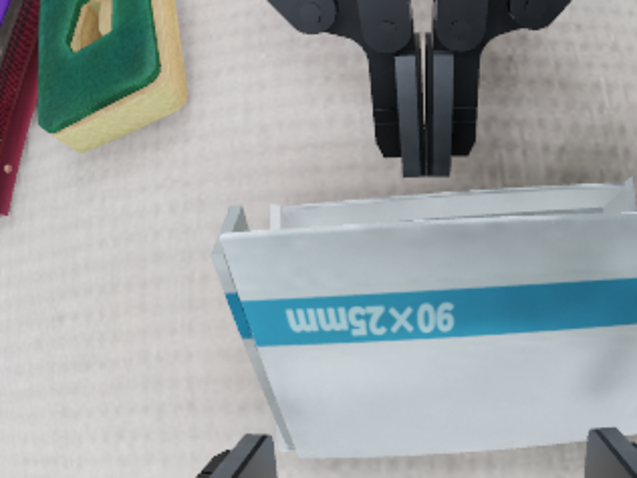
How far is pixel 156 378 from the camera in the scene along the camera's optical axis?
232 mm

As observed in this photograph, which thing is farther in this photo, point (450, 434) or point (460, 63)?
point (450, 434)

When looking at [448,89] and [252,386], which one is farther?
[252,386]

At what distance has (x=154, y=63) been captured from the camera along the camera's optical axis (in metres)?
0.23

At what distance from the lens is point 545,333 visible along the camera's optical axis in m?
0.13

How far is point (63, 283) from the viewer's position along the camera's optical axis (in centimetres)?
25.2

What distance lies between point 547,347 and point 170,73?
0.644 ft

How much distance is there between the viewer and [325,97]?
0.25 metres

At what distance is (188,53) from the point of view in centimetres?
26.8

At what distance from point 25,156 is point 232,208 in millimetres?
197

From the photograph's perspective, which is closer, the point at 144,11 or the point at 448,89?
the point at 448,89

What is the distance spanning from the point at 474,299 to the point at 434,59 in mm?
60

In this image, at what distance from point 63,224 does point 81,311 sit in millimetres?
46

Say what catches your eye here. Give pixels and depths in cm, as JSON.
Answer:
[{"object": "yellow green sponge", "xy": [121, 89], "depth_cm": 23.2}, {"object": "white box", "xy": [589, 303], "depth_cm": 12.3}]

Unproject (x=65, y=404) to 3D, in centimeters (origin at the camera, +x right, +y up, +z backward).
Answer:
(-12.5, -7.6, -23.8)

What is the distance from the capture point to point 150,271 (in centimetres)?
24.3

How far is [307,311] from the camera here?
13.3cm

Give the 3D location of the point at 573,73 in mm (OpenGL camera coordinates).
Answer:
(116, 79, -227)
